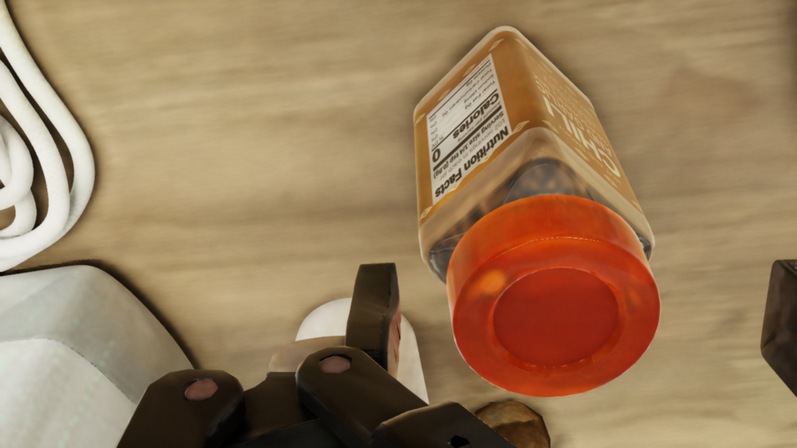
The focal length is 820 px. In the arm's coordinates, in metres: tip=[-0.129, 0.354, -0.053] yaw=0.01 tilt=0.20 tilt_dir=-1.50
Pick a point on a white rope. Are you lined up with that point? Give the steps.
White rope: at (12, 152)
Going straight down, the gripper lands at: (553, 225)
Offset right in the image ~ -0.158 m
Offset up in the image ~ -0.013 m (as if seen from straight overhead; perspective puts the point's pixel above the landing spot)
Image right, in the arm's axes = (cos(yaw), sin(yaw)) = (cos(0.01), sin(0.01)) = (1.000, 0.010)
Image up, in the arm's axes = (-sin(yaw), cos(yaw)) = (-0.010, 1.000)
Move = offset right * image right + offset up * image up = -0.158 * (1.000, 0.010) + (-0.013) * (-0.010, 1.000) = (-0.158, -0.015) m
New position = tip + move = (-0.129, 0.354) + (-0.158, -0.015) = (-0.287, 0.339) m
Distance to move = sqrt((-0.158)**2 + (-0.015)**2) = 0.159 m
Lined up (within 0.02 m)? 0.159 >= 0.02, so no
